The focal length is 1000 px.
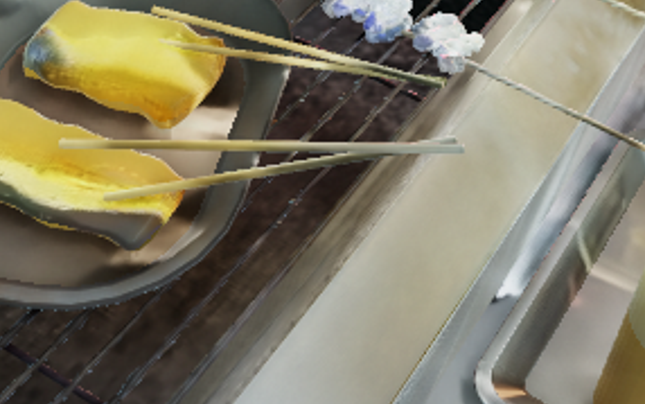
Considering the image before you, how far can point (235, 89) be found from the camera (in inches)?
23.89

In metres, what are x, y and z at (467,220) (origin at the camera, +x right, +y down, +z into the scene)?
(0.089, 0.011, 0.606)

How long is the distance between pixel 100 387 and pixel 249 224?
165mm

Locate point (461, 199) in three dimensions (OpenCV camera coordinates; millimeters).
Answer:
(85, -1, 610)

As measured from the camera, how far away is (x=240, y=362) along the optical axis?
0.51 metres

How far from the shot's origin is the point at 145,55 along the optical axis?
591mm

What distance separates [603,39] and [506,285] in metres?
0.22

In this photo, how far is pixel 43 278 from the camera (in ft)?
1.73

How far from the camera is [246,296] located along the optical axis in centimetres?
77.1

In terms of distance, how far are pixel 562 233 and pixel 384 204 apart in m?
0.27

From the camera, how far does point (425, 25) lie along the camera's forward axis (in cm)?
63.0

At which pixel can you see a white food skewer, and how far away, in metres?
(386,25), 0.633 metres

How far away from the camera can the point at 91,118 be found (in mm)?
593

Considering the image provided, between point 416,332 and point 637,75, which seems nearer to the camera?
point 416,332

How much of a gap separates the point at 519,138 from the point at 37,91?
0.968 feet

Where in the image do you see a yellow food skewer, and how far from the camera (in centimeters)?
(95,202), 53.8 centimeters

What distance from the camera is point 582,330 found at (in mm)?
772
